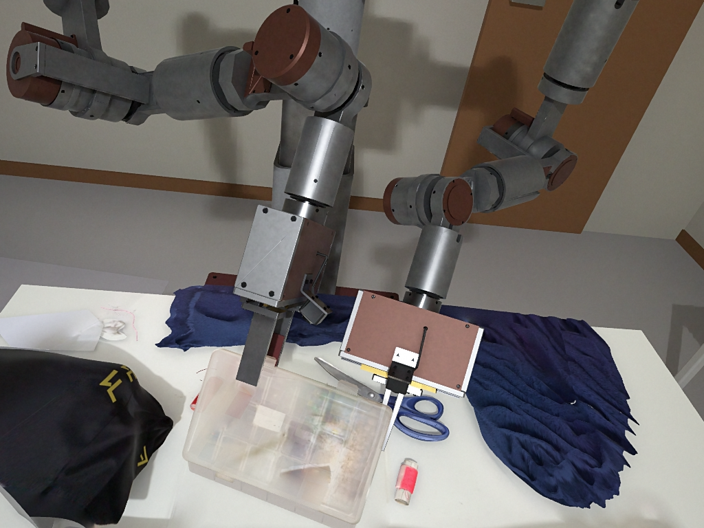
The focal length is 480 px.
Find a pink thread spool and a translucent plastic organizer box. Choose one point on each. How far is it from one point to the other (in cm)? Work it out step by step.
Pink thread spool: pixel (405, 485), depth ≈ 56.0 cm
Translucent plastic organizer box: pixel (285, 448), depth ≈ 51.0 cm
Gap across the image ≈ 14.5 cm
Depth gap = 56.0 - 51.0 = 5.0 cm
Total distance = sqrt(gap across the image^2 + depth gap^2) = sqrt(14.5^2 + 5.0^2) = 15.3 cm
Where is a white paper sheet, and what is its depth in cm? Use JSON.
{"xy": [51, 333], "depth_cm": 66.5}
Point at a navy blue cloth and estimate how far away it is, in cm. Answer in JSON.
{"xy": [568, 352], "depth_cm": 74.6}
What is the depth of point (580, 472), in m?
0.588
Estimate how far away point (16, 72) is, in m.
0.545
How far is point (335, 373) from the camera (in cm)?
67.3
